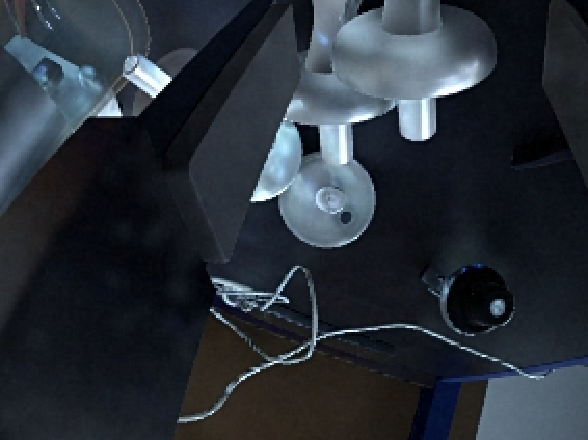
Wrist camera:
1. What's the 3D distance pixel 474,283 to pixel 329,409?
roughly 47.3 cm
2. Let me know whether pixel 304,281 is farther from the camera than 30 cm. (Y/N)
Y.
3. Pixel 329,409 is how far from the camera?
About 61.4 cm.
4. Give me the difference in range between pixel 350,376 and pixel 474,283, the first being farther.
Depth difference is 43.1 cm.
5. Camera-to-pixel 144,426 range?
About 3.9 cm.
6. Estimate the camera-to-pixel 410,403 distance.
It's 62.6 cm away.
